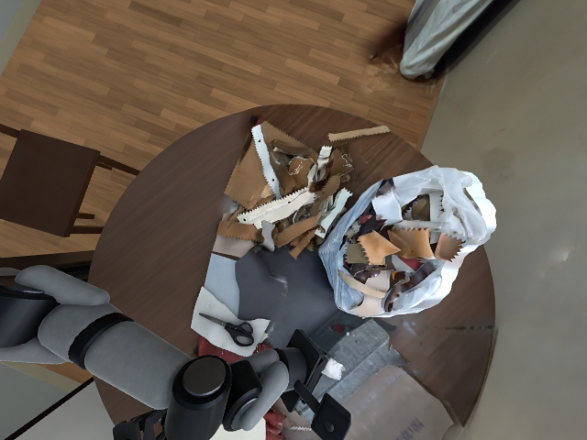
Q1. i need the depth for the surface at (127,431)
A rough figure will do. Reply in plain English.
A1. Its depth is about 35cm.

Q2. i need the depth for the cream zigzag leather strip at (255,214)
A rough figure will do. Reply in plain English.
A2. Its depth is about 48cm.

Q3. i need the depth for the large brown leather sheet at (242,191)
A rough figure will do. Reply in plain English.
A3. Its depth is about 50cm.

